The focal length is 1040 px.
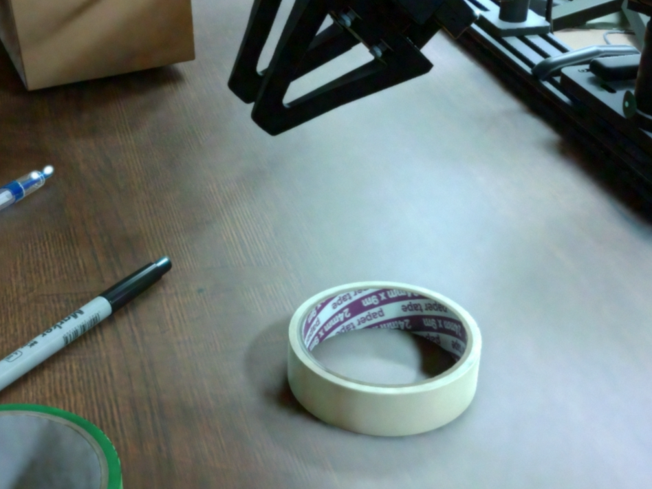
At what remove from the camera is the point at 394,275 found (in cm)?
57.6

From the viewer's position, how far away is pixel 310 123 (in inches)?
29.48

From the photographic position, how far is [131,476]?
0.435m

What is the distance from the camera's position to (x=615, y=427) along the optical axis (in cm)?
47.0

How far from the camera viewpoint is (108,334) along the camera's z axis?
1.710 feet

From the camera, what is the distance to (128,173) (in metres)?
0.674

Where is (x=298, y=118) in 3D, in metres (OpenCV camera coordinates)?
(-0.013, -0.057, 0.476)

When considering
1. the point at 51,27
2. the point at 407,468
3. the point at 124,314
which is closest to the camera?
the point at 407,468

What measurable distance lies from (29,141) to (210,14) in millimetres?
295

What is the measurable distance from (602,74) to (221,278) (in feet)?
1.019

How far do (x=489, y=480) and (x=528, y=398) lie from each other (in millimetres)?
61

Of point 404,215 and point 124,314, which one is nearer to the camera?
point 124,314

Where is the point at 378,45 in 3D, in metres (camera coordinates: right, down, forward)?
(0.023, -0.088, 0.460)

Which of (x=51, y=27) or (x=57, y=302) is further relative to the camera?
(x=51, y=27)

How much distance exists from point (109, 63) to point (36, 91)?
0.059 meters

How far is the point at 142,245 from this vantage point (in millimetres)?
597

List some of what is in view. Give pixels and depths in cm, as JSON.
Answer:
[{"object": "white tape roll", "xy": [360, 307], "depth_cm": 52.3}]

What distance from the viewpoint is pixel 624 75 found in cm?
70.9
